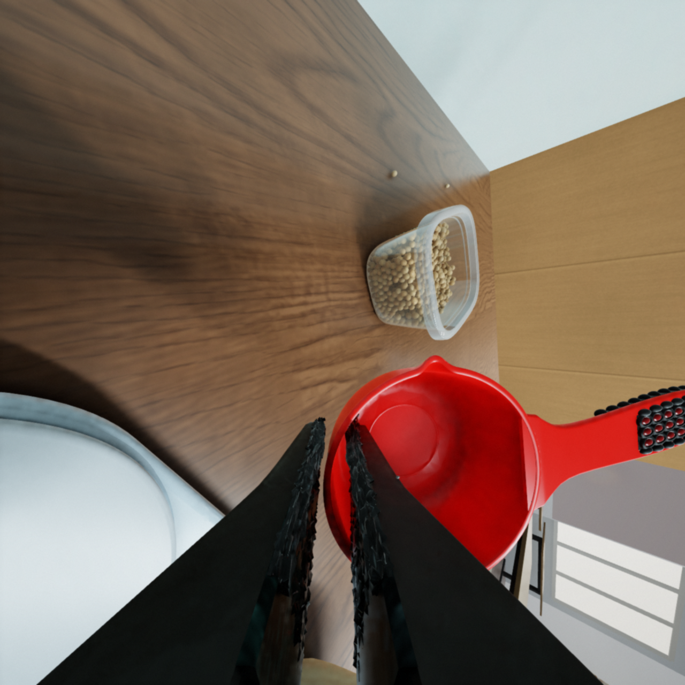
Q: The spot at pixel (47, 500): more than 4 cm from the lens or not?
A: Yes
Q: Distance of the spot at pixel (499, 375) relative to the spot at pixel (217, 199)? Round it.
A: 94 cm
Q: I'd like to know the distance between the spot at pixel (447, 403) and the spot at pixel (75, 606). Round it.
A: 15 cm
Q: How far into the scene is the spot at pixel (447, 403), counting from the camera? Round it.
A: 10 cm
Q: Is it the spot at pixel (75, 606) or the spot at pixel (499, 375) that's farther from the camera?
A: The spot at pixel (499, 375)
